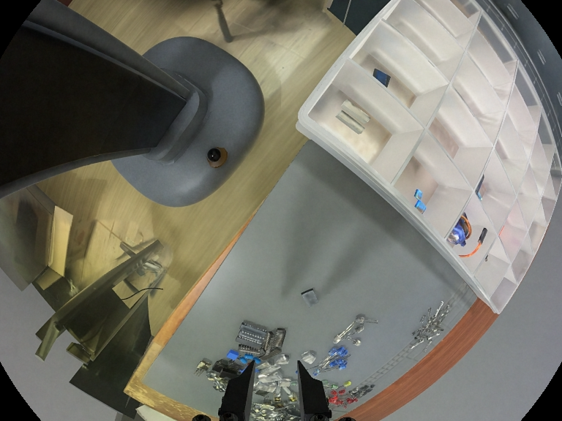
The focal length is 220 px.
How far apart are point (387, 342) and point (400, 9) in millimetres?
323

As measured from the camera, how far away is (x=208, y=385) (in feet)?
0.692

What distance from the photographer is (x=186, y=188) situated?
62.2 centimetres

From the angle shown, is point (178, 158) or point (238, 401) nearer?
point (238, 401)

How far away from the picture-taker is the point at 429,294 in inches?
7.28

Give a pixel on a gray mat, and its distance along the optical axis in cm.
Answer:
(369, 275), 17.5 cm

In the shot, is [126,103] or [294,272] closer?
[294,272]

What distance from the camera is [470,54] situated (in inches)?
4.57

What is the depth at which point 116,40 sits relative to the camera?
0.485 feet

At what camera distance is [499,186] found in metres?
0.135

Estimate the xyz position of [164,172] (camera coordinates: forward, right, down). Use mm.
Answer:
(602, -357, -118)

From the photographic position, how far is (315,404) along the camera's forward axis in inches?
3.18

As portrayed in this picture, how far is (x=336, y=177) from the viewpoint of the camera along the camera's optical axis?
156 millimetres

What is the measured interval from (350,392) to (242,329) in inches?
7.66

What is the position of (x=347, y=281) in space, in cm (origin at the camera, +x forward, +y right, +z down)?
(17.6, 5.7, 6.0)

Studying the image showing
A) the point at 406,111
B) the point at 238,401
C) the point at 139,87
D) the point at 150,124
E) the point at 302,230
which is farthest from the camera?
the point at 150,124

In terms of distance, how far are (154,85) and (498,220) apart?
511mm

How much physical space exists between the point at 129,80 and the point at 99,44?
97mm
